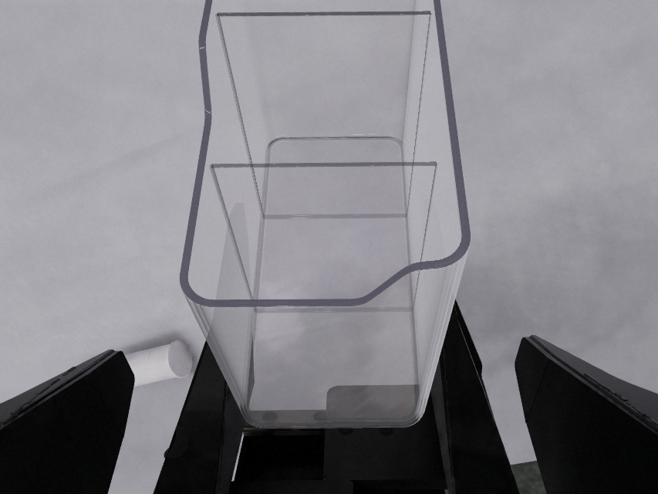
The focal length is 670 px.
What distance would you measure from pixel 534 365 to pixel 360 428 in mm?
120

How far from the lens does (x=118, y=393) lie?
145mm

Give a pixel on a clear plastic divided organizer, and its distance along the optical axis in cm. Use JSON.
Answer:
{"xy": [277, 263], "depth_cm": 20.9}

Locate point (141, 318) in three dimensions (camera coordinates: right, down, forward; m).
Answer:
(-0.131, 0.050, 0.475)

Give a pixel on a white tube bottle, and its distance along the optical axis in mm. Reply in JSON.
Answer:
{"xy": [178, 364], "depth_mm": 461}

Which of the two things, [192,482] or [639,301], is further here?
[639,301]

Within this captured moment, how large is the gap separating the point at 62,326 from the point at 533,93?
0.364 meters

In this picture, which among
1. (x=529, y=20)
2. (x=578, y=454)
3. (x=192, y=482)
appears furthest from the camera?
(x=529, y=20)

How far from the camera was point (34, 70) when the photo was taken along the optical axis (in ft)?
1.354

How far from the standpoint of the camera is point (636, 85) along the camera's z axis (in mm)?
328

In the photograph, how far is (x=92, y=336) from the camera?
0.494 meters

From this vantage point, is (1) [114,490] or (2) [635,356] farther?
(1) [114,490]

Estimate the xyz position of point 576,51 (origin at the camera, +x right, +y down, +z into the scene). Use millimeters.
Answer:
(123, -97, 329)

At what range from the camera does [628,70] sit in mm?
326

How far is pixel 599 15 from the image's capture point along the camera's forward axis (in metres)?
0.319

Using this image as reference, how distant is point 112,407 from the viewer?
0.141 meters

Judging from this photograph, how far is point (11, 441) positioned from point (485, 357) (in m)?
0.348

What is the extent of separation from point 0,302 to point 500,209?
0.367 m

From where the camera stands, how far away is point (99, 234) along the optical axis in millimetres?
453
